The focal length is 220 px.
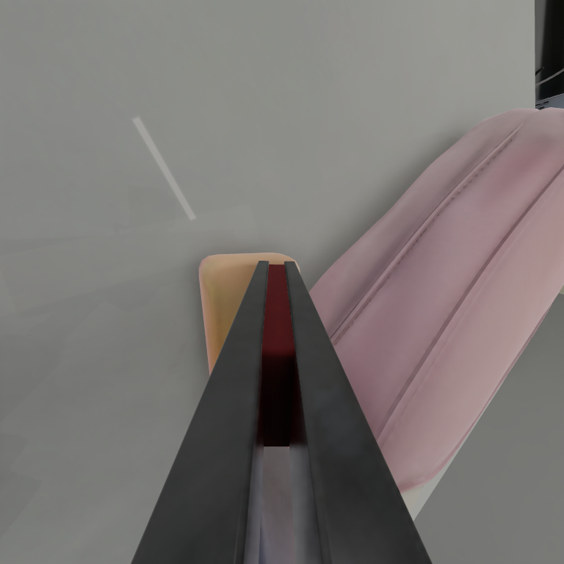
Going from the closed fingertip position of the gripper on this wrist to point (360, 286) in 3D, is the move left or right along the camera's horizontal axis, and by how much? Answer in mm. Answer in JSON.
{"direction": "right", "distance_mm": 33}

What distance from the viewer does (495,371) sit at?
0.340 ft

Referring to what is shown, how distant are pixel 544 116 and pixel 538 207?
6.6 cm

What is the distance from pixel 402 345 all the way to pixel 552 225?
0.096m

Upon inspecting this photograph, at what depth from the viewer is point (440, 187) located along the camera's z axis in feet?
0.326

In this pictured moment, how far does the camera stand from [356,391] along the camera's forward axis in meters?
0.061

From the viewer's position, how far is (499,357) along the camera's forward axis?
9.9 centimetres

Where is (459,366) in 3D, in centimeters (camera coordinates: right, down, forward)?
(5.9, 2.8, 7.2)

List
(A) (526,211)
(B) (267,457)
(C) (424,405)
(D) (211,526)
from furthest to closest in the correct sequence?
1. (B) (267,457)
2. (A) (526,211)
3. (C) (424,405)
4. (D) (211,526)

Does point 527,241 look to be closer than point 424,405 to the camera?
No

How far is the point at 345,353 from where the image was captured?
0.070 metres

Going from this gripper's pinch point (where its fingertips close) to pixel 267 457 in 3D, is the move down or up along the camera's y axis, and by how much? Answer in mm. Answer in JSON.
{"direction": "down", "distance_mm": 85}

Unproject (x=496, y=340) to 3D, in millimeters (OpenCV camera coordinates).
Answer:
(86, 24, 87)

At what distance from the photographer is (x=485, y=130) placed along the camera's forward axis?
4.48 inches

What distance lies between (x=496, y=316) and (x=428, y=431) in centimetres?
5.2

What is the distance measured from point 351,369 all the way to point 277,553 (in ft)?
0.270

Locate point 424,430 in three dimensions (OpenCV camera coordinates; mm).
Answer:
(45, 46, 67)

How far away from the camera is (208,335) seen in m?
0.077

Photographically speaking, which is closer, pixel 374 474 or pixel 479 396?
pixel 374 474

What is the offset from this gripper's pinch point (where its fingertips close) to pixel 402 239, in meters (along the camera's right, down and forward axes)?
(0.053, -0.023, 0.017)

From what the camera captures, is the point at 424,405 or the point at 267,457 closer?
the point at 424,405

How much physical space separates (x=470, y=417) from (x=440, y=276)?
0.080m

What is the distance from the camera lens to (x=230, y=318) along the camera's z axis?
7.6 centimetres

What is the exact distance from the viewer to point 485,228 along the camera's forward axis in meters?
0.083

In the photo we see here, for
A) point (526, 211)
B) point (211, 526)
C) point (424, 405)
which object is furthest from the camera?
point (526, 211)

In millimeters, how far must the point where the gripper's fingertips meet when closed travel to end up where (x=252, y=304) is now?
32

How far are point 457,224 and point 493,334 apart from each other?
45 mm
